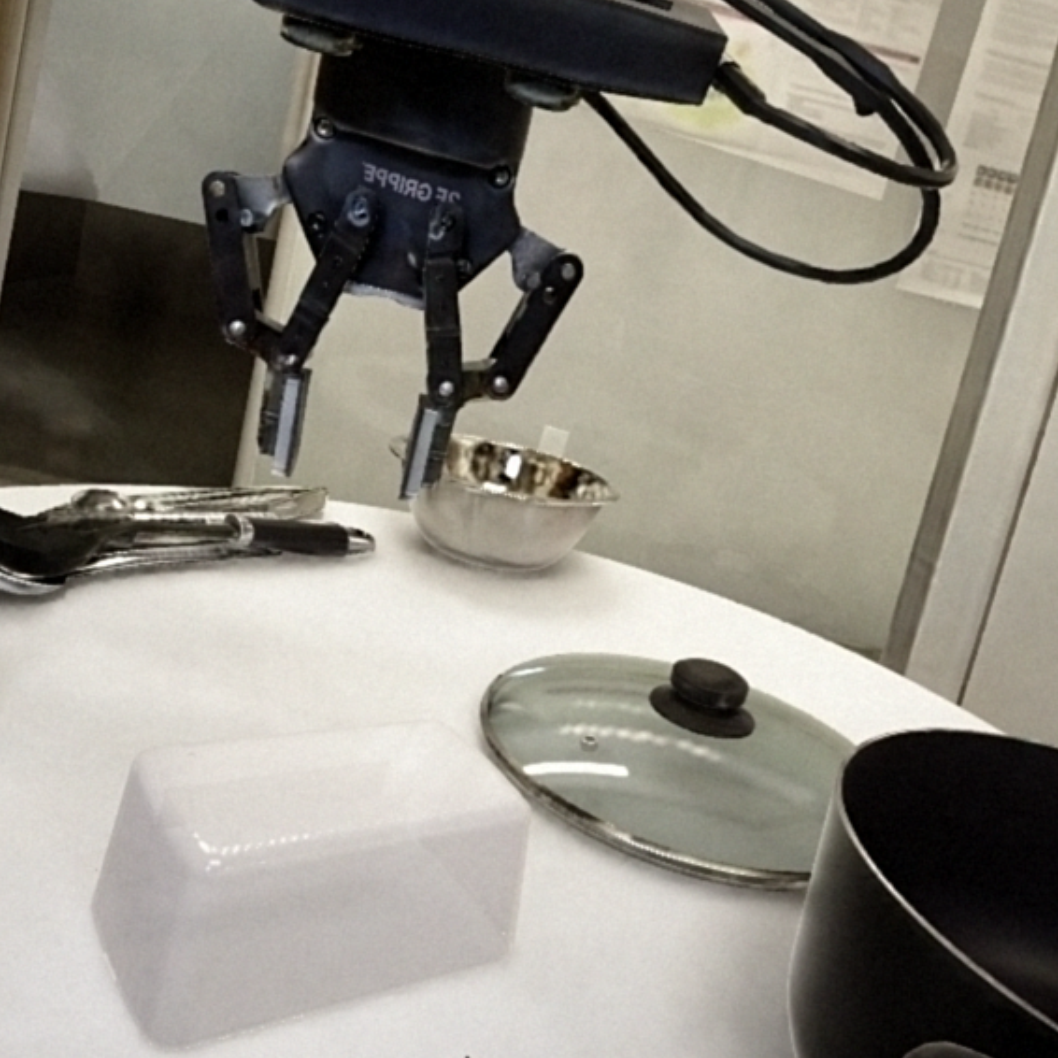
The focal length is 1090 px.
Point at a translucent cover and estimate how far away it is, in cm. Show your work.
Position in the image: (298, 843)
Endpoints: (93, 918), (525, 800)
Size in pixels = √((525 − 93)² + (918 − 800)²) = 448 px
Actual size ≈ 15.6 cm
Depth = focal length × actual size ÷ size in pixels = 1090 × 15.6 ÷ 448 = 38.0 cm
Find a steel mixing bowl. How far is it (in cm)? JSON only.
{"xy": [500, 485], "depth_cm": 101.0}
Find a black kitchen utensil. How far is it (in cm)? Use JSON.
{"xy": [45, 559], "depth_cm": 64.7}
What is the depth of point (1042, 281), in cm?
110.1
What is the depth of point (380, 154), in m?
0.373
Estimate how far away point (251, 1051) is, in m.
0.353
